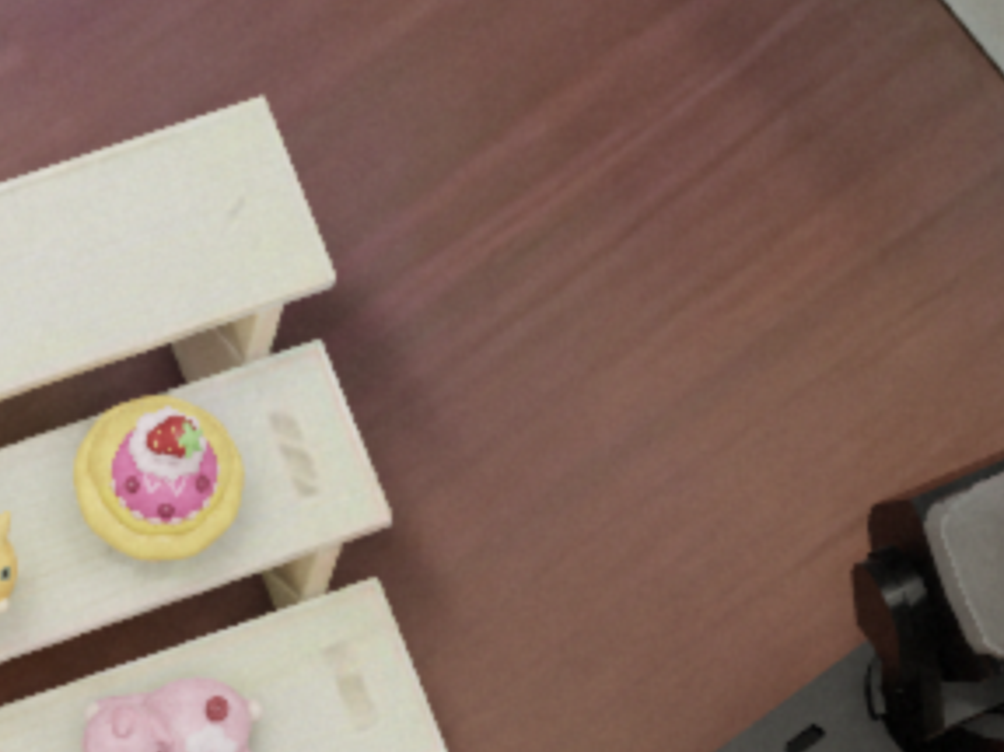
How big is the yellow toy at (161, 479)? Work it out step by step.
Actual size ≈ 5.5 cm
Opposite edges: (73, 479), (244, 479)
Size in pixels = 244 - 73 = 171 px
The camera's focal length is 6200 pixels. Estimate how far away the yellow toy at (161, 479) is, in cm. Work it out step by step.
Distance from the camera = focal length · actual size / size in pixels = 6200 · 5.5 / 171 = 199.4 cm
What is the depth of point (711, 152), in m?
2.18
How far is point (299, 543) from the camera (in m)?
2.01
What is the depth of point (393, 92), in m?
2.18
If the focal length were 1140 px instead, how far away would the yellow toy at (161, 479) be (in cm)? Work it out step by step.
Distance from the camera = focal length · actual size / size in pixels = 1140 · 5.5 / 171 = 36.7 cm
